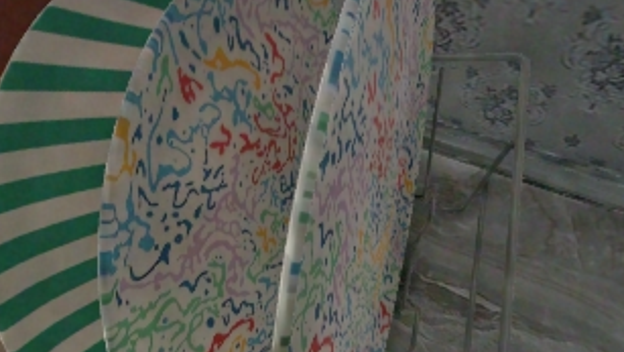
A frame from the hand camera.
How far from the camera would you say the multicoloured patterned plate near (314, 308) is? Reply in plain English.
I'd say 113 millimeters.
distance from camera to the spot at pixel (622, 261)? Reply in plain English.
The depth is 292 millimeters.
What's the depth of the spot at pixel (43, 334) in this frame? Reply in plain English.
The depth is 140 millimeters.
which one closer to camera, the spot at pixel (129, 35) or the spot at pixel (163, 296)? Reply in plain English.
It looks like the spot at pixel (163, 296) is nearer.
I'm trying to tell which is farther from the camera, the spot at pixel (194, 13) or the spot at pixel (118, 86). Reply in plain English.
Probably the spot at pixel (118, 86).
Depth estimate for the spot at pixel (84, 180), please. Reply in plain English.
The camera is 157 millimeters from the spot at pixel (84, 180).
